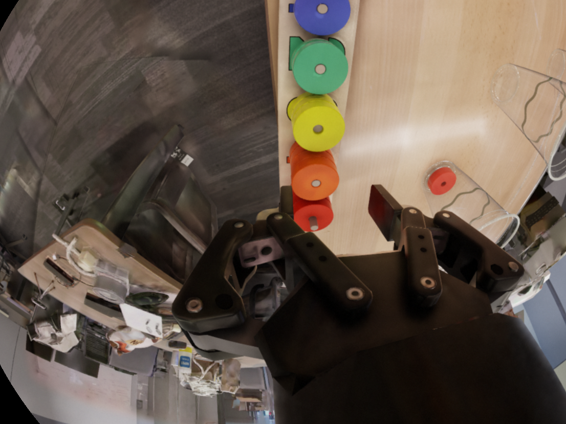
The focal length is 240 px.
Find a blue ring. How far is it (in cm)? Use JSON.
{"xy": [318, 26], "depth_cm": 13.2}
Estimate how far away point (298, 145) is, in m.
0.197
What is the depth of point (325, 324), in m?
0.063
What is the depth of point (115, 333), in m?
1.042
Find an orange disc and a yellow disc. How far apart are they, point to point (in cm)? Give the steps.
Orange disc: pixel (320, 166), depth ≈ 17.5 cm
Yellow disc: pixel (333, 130), depth ≈ 16.7 cm
Difference in the image plane ≈ 2.7 cm
Depth difference = 17.5 − 16.7 = 0.8 cm
Straight-line distance = √(difference in the image plane² + depth difference²) = √(2.7² + 0.8²) = 2.8 cm
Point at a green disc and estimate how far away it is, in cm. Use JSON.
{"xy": [333, 70], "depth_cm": 14.7}
